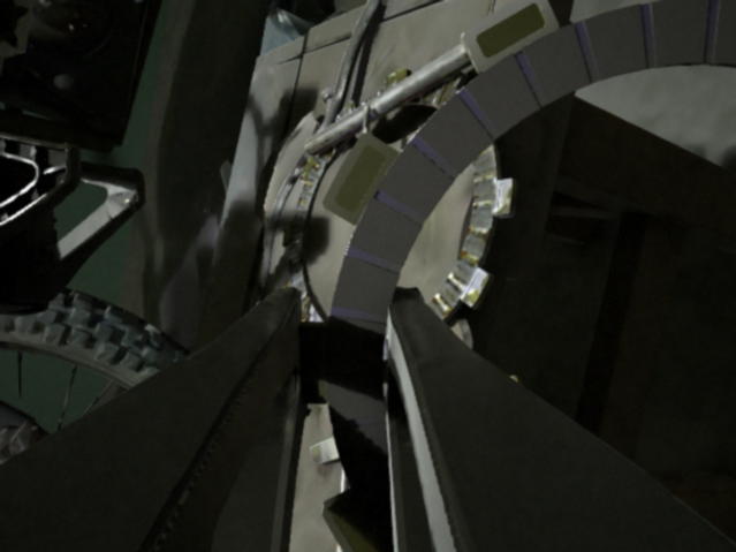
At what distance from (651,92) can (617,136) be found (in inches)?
11.54

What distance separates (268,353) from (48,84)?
969mm

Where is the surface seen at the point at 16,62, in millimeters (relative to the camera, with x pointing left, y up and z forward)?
(466, 283, 873)

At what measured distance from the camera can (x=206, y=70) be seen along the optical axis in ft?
5.613

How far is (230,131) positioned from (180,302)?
0.418 metres

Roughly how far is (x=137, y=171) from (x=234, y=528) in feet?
0.605

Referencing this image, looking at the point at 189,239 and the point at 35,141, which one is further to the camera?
the point at 189,239

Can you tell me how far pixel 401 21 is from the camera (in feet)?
0.950

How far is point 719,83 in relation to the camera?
0.512 metres

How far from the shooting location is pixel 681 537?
42 mm

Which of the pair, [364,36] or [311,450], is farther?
[364,36]

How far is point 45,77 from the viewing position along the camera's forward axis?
0.894 metres

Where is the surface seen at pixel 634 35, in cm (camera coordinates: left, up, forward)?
(-3.8, 3.4, 9.3)

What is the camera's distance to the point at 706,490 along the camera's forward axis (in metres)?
0.399

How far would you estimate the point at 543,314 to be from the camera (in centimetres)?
62.0

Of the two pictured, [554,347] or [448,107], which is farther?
[554,347]

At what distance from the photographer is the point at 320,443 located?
261mm
